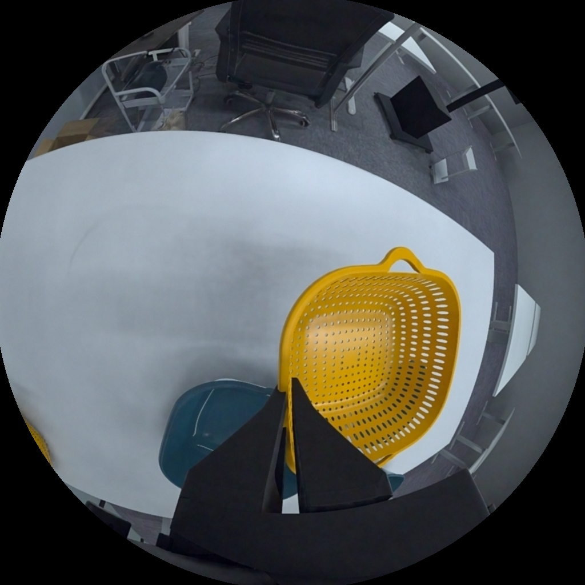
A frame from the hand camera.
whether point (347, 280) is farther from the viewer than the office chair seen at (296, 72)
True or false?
false
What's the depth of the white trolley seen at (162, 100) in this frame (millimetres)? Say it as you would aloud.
four hundred sixty-four millimetres
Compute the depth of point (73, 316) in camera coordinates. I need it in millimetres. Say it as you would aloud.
one hundred seventy millimetres
